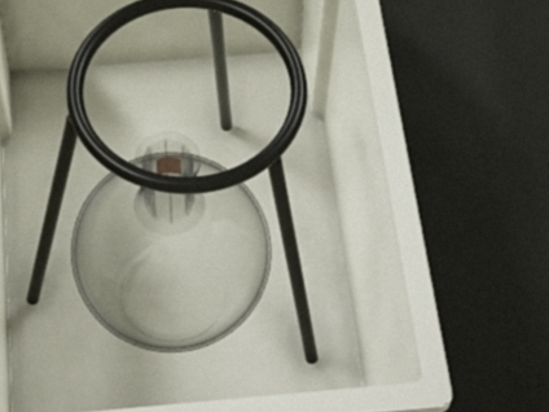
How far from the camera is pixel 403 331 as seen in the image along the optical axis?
49.2cm

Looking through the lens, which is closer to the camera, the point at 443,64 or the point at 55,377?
the point at 55,377

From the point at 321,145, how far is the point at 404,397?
19.9cm

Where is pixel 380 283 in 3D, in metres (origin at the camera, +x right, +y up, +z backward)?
(0.038, -0.028, -0.532)

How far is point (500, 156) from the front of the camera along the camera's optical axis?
646 mm

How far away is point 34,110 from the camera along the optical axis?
644 mm

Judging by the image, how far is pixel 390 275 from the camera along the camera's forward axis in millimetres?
509

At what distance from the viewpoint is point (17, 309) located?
0.596 m

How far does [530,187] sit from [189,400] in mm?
176

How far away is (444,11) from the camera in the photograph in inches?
26.94

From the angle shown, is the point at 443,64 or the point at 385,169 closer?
the point at 385,169

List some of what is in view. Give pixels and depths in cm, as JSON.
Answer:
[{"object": "black tripod stand", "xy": [183, 184], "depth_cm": 48.4}, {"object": "clear flask", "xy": [126, 276], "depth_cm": 53.7}]

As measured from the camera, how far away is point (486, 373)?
0.594 m

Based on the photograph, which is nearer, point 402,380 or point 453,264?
point 402,380

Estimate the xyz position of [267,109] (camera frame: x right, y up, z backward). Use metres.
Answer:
(-0.003, 0.042, -0.650)

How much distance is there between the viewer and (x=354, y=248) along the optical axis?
58.9 cm

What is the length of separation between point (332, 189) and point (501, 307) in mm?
86

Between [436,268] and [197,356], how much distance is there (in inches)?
4.22
